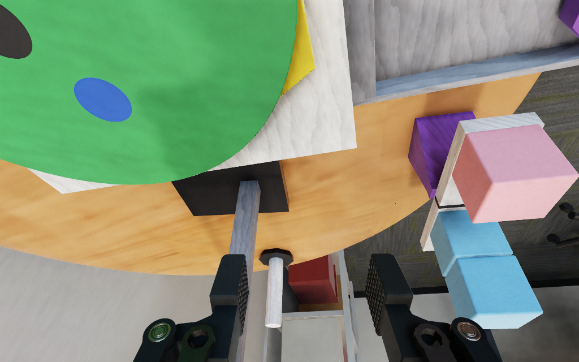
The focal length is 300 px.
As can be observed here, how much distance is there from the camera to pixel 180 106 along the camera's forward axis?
8.0 cm

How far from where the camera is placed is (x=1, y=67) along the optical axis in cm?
7.2

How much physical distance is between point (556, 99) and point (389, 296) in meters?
1.422

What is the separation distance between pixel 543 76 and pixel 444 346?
1.325 m

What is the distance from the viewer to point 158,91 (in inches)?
3.02

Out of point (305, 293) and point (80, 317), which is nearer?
point (80, 317)

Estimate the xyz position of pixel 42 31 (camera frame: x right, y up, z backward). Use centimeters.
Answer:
(-5.4, 3.3, -6.5)

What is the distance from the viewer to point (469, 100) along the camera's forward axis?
7.44 inches

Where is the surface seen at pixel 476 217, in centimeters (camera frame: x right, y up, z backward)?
(8.3, -1.6, -13.2)

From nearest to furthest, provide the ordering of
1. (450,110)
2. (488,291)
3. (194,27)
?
(194,27) < (488,291) < (450,110)

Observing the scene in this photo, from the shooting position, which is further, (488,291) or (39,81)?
(488,291)

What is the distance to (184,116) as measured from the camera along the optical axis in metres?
0.083

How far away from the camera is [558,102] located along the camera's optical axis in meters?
1.096

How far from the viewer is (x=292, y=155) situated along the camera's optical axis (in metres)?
0.111

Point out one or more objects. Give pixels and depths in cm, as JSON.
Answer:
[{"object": "plank", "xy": [444, 190], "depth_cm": 16.5}, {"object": "blue building block", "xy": [453, 232], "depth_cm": 17.1}, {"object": "pink building block", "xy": [491, 174], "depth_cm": 11.7}, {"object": "post", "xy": [273, 320], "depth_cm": 31.1}]

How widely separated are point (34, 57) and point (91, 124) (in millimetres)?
20

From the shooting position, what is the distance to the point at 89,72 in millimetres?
73

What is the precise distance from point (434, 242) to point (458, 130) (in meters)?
0.085
